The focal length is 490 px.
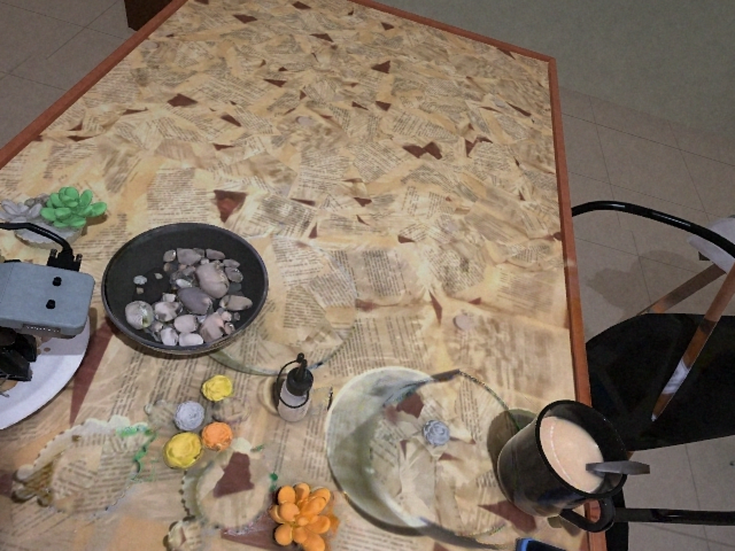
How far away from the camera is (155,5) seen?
76.35 inches

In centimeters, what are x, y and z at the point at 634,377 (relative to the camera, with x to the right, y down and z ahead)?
(37.4, 14.2, 69.2)

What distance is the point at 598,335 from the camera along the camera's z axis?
65.2 centimetres

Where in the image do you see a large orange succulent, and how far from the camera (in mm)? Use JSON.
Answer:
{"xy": [306, 528], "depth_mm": 415}

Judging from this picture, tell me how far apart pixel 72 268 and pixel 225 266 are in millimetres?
173

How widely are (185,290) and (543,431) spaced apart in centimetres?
36.7

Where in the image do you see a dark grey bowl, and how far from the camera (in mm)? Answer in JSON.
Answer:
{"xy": [128, 268], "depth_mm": 498}

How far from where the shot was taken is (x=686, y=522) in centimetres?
53.0

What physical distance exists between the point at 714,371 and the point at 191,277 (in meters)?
0.677

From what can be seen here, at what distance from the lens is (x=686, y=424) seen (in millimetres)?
749

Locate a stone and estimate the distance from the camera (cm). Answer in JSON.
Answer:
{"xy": [134, 313], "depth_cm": 46.4}

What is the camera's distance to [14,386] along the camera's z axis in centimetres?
43.1

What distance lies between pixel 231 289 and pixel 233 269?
0.022 m

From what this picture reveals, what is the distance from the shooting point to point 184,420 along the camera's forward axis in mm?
441

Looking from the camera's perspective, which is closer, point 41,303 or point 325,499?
point 41,303

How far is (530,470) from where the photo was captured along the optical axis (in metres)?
0.431

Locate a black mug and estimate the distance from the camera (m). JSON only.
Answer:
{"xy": [573, 428], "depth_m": 0.461}

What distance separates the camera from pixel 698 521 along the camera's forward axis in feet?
1.732

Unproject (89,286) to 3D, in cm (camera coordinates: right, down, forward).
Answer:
(-21.4, 0.8, 37.9)

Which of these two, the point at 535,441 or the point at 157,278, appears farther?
the point at 157,278

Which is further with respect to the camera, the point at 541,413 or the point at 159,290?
the point at 159,290
